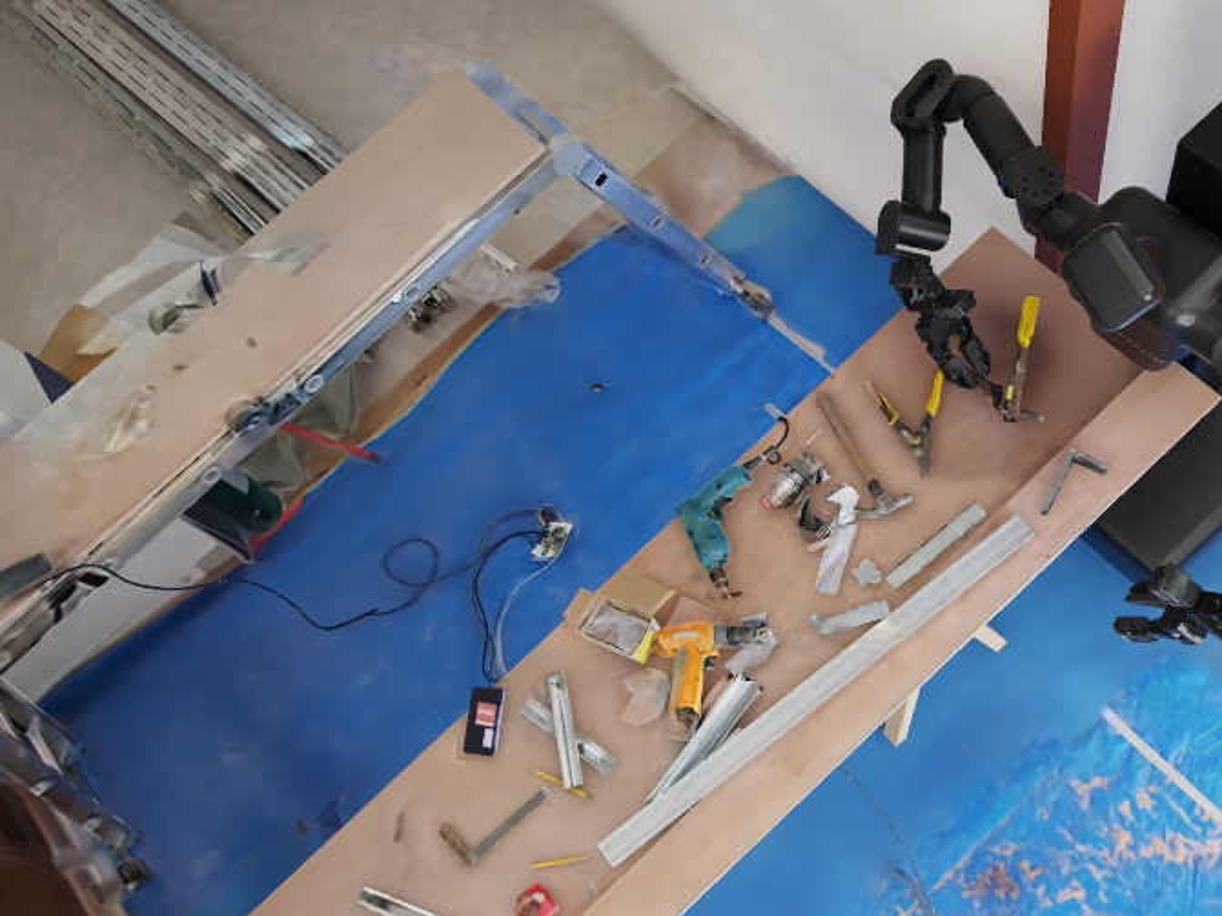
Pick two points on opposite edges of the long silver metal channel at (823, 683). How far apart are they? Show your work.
Actual span ≈ 100.4 cm
Opposite edges: (604, 856), (1025, 524)
Span in pixels = sqrt((1025 - 604)^2 + (856 - 524)^2) = 536 px
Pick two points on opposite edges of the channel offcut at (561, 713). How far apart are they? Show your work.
Actual span ≈ 22.7 cm
Opposite edges: (555, 674), (573, 786)
Span in pixels = sqrt((573 - 555)^2 + (786 - 674)^2) = 113 px
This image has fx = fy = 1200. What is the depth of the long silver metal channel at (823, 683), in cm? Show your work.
Distance from the camera = focal length * actual span / span in pixels = 1200 * 100.4 / 536 = 224.8 cm
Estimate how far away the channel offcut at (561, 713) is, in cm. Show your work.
Distance from the camera = focal length * actual span / span in pixels = 1200 * 22.7 / 113 = 241.1 cm
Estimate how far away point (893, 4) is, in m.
2.432
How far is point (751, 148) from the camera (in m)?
3.623
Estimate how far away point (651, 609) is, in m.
2.330
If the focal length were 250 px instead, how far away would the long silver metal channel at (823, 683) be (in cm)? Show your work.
Distance from the camera = focal length * actual span / span in pixels = 250 * 100.4 / 536 = 46.8 cm
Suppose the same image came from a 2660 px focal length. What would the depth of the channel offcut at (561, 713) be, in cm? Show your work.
Distance from the camera = focal length * actual span / span in pixels = 2660 * 22.7 / 113 = 534.4 cm
